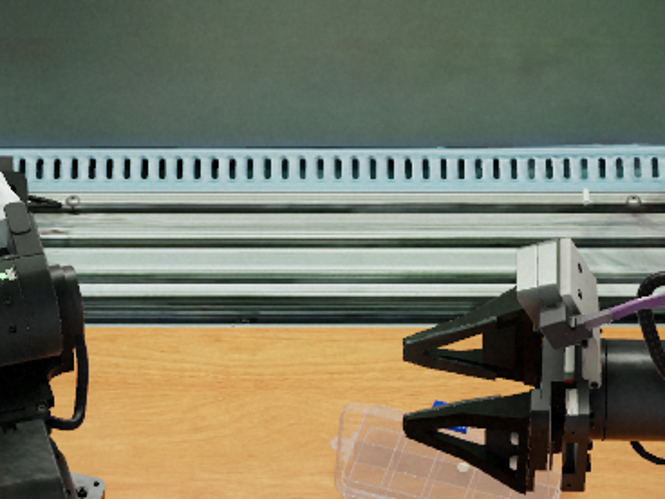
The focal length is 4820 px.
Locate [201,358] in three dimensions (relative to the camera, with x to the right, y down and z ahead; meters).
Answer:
(-0.080, 0.067, 2.940)

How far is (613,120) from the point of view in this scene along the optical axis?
3091 mm

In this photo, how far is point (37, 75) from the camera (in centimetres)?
311.4

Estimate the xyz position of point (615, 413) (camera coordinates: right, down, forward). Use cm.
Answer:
(15.6, 9.0, 266.2)

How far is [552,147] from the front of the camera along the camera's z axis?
3.07 meters

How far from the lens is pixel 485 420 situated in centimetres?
264.6

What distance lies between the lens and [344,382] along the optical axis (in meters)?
2.93

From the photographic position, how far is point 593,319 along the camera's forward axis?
260.4cm

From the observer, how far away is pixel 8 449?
2.43m

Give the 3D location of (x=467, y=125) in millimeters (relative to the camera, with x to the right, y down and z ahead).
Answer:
(86, -79, 3086)

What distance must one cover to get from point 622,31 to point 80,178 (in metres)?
0.38

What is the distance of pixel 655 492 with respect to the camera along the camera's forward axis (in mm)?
2871

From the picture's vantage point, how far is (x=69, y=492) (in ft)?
8.01
